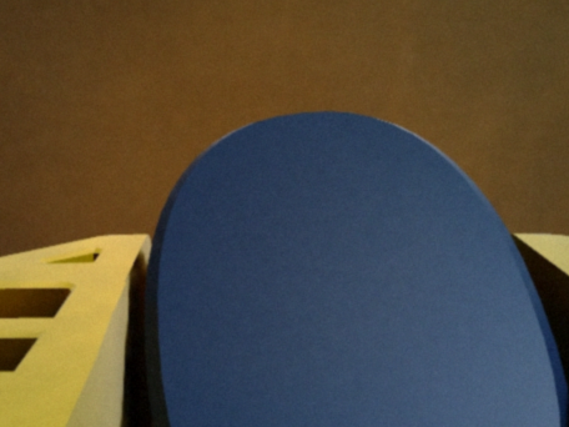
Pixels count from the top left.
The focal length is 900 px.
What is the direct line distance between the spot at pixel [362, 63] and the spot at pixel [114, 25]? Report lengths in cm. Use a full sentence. The spot at pixel [362, 63] and the spot at pixel [114, 25] sit about 5.5cm from each other.
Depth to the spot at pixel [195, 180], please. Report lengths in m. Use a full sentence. Relative to the camera, the spot at pixel [195, 180] sits at a depth of 0.079m.
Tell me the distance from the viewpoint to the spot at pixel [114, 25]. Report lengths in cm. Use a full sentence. Measured from the camera, the spot at pixel [114, 25] is 17.4cm away.
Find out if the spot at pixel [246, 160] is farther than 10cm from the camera No
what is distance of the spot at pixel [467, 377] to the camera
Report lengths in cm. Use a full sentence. The estimated depth of the spot at pixel [467, 377] from the camera is 6.7cm.
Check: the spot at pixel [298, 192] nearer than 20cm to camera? Yes
